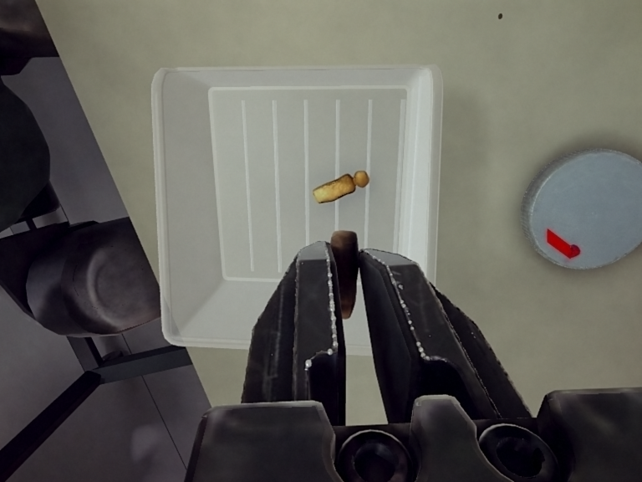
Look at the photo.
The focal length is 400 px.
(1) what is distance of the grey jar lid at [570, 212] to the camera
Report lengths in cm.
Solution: 16.5
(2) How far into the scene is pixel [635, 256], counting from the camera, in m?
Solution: 0.177
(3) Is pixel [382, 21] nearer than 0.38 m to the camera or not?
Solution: yes
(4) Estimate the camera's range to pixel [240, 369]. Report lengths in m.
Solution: 0.213
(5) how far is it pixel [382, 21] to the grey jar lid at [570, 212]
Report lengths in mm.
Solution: 108
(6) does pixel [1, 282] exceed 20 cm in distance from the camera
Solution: yes
